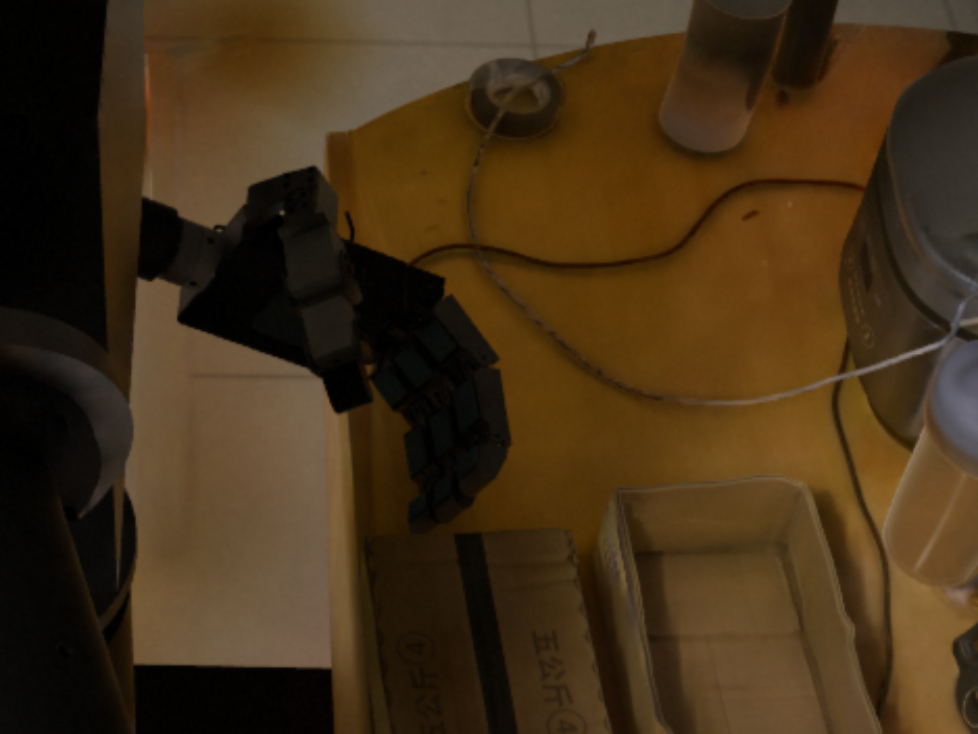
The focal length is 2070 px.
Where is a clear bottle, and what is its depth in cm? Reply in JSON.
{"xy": [926, 549], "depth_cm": 135.7}
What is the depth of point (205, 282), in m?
1.33
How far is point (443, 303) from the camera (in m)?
1.36
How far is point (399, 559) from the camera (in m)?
1.28
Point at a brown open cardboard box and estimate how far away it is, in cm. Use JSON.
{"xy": [745, 680], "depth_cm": 132.8}
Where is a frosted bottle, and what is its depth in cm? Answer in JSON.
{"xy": [720, 57], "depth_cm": 156.4}
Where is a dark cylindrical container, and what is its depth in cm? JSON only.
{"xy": [810, 1], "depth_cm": 160.3}
